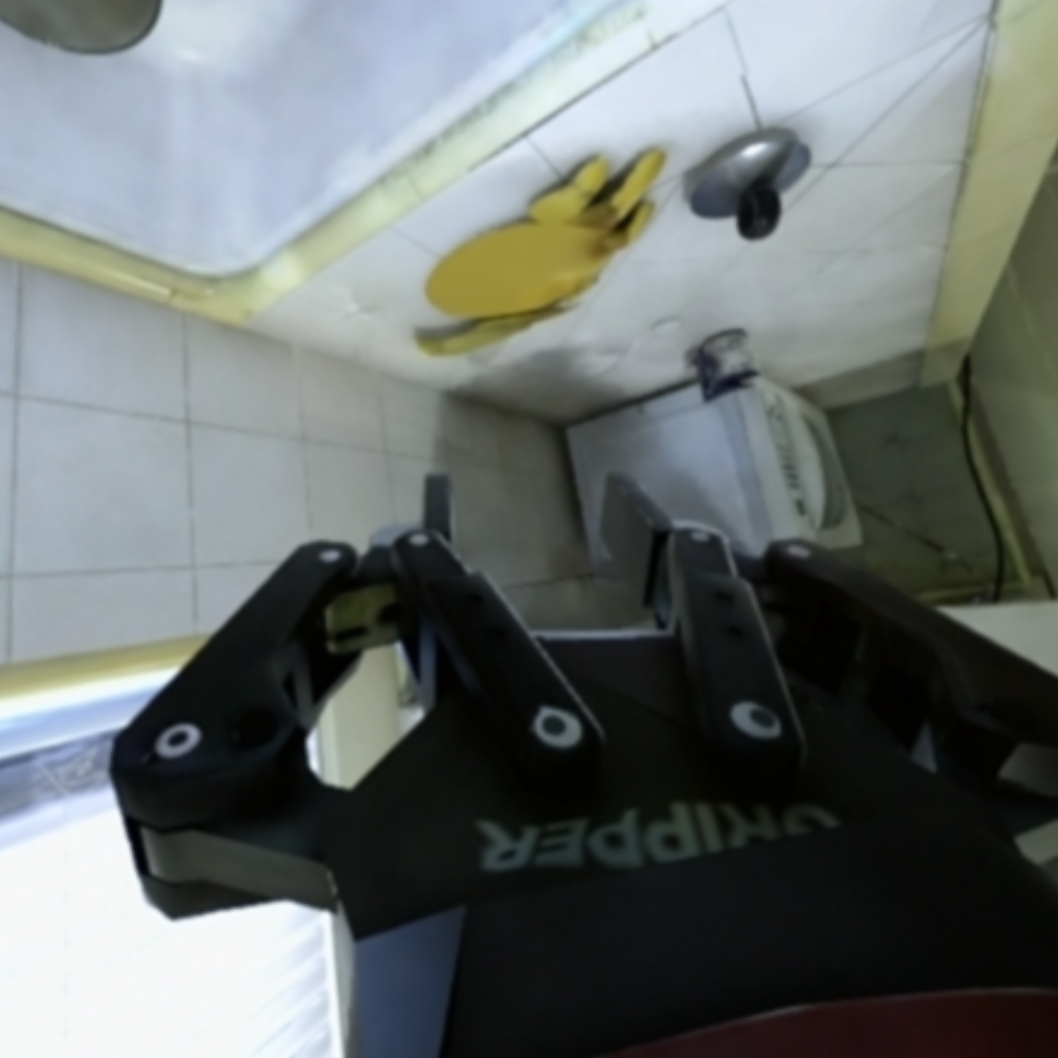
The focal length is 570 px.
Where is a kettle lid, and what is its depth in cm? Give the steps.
Pixel: (754, 166)
Edges: (710, 154), (783, 194)
Span in the image = √((783 - 710)² + (194 - 154)²) = 83 px
True span ≈ 5.3 cm
Depth = focal length × true span / span in the image = 570 × 5.3 / 83 = 36.4 cm
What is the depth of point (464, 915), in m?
0.043
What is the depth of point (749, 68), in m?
0.310
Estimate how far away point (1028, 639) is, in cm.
58.1
